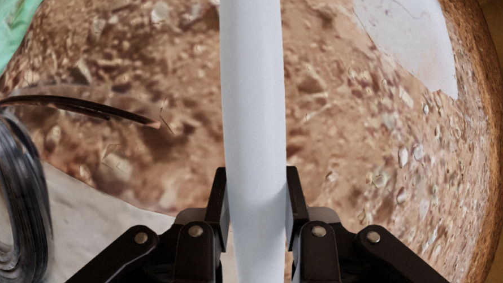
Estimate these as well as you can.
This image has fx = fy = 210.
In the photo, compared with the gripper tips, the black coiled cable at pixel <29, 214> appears lower.
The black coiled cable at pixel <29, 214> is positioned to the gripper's left.
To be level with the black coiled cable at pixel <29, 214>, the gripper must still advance 5 millimetres.
